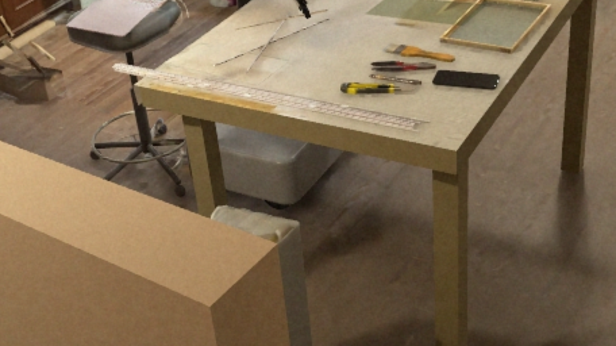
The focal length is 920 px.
Prompt: I want to know how far the black phone seen at (492, 84) is from the camera. A rough figure will do. Answer in a sentence.
Response: The black phone seen at (492, 84) appears at a camera distance of 2.5 m.

Prompt: Say the depth of the spot at (170, 177). A rough figure will do. Answer in a sentence.
Response: The depth of the spot at (170, 177) is 3.8 m.

Prompt: Which of the two, the spot at (274, 169) or the spot at (161, 80), is further from the camera? Answer in a sentence.
Response: Comparing the spot at (161, 80) and the spot at (274, 169), the more distant object is the spot at (274, 169).

Prompt: How much larger is the depth of the spot at (150, 33) than that of the spot at (409, 118)? A rough figure will do. Answer in a sentence.
Response: With the spot at (409, 118) set to zero depth, the spot at (150, 33) sits at 1.2 m.

Prompt: Checking: how far is the spot at (292, 168) from my camera right now? A rough figure will do. Answer in a sentence.
Response: The estimated depth of the spot at (292, 168) from the camera is 3.5 m.

Prompt: From where this photo was taken, how far away is the spot at (93, 14)? A rough figure will do. Answer in a sentence.
Response: The spot at (93, 14) has a depth from the camera of 3.7 m.

Prompt: how far is it the spot at (409, 118) to the black phone seen at (492, 84)
A rough figure will do. Answer in a sentence.
Response: Taking depth into account, the spot at (409, 118) and the black phone seen at (492, 84) are 0.3 m apart.

